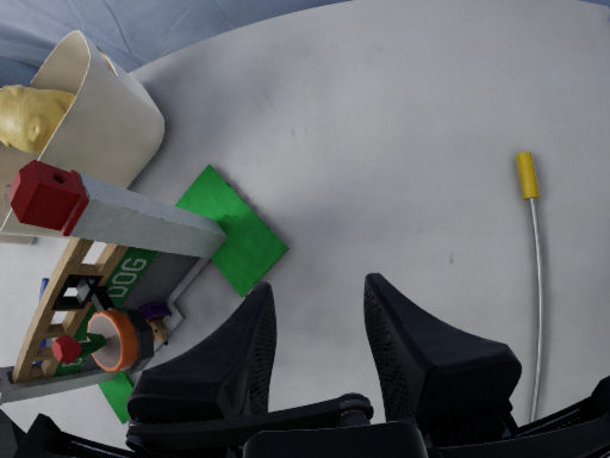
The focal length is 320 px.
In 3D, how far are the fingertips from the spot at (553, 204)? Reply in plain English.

The distance separating the spot at (553, 204) from the fingertips is 24.6 cm.

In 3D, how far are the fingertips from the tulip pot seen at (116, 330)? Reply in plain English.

The distance separating the tulip pot seen at (116, 330) from the fingertips is 15.2 cm.

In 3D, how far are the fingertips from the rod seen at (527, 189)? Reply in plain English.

The distance separating the rod seen at (527, 189) from the fingertips is 21.8 cm.

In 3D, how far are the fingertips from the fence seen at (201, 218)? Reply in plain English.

The distance separating the fence seen at (201, 218) from the fingertips is 19.1 cm.

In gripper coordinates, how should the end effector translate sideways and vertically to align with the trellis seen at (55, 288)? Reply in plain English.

In the tool frame, pointing the fingers straight at the trellis seen at (55, 288) calls for a shift of 18.6 cm left and 3.3 cm down.

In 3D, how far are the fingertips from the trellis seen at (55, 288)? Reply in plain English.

The distance separating the trellis seen at (55, 288) from the fingertips is 19.3 cm.

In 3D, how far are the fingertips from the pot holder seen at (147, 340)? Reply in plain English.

The distance separating the pot holder seen at (147, 340) from the fingertips is 15.0 cm.

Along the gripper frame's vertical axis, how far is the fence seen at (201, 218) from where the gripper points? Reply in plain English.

The up/down offset of the fence seen at (201, 218) from the tool axis, in the gripper's frame, is 2.6 cm down.

